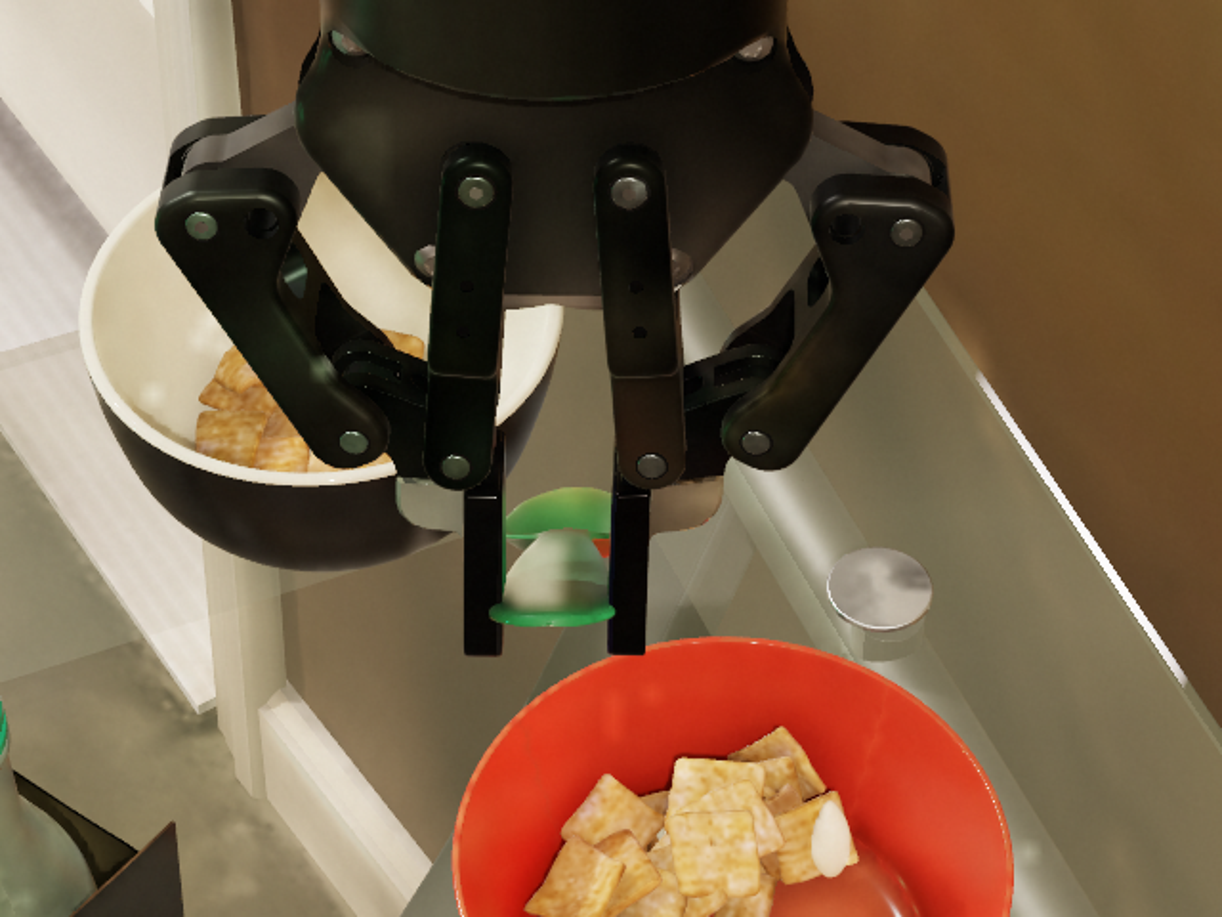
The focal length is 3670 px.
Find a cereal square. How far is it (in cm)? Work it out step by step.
Position in the image: (732, 847)
Opposite edges: (725, 760), (725, 893)
Apparent size = 893 − 760 = 133 px
Physical size ≈ 3.0 cm
Distance = focal length × physical size ÷ apparent size = 3670 × 3.0 ÷ 133 = 82.8 cm
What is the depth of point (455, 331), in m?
0.614
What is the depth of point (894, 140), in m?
0.619
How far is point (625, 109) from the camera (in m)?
0.597
